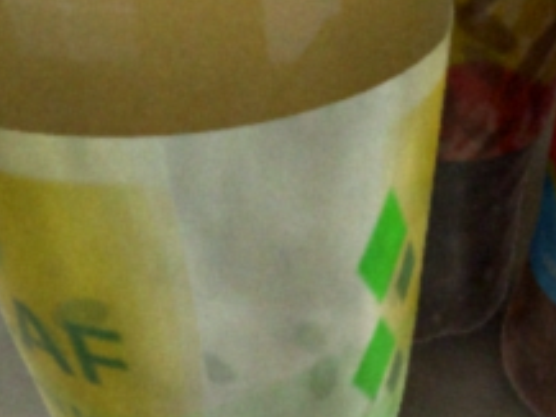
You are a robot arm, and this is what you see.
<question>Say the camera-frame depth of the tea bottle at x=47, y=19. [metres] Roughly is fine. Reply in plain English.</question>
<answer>Somewhere near 0.05 m.</answer>
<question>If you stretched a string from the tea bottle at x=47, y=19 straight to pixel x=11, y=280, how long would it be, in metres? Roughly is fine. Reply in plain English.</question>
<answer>I get 0.03 m.</answer>
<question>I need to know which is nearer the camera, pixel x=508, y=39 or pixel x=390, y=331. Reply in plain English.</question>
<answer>Should be pixel x=390, y=331.</answer>
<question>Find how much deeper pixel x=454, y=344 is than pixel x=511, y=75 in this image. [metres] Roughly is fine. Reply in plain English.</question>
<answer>About 0.06 m.</answer>
